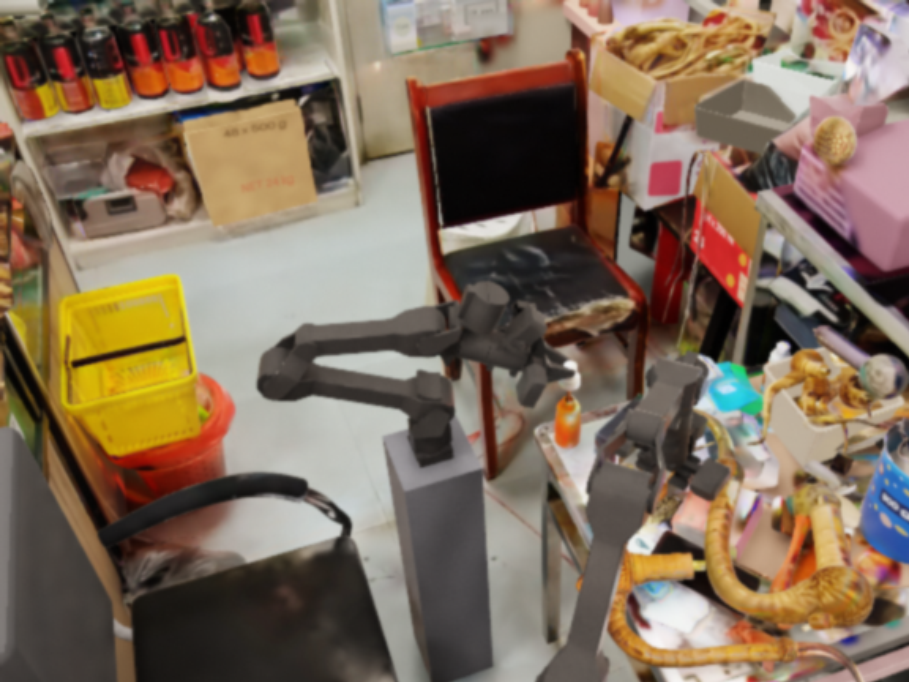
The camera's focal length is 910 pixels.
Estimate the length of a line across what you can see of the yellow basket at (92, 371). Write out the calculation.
Actual span ~ 28.9 cm
Opposite edges: (61, 381), (195, 357)
Apparent span = sqrt((195 - 61)**2 + (381 - 357)**2) = 136 px
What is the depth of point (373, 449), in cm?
250.8
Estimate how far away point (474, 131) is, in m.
2.263
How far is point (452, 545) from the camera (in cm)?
167.7
